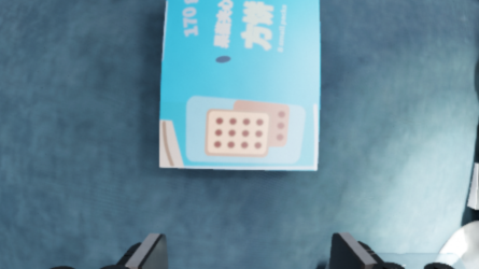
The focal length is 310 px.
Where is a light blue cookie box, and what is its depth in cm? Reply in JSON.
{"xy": [220, 70], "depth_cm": 25.6}
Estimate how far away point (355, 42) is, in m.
0.308
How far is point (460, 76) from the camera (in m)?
0.314
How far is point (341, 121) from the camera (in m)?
0.315
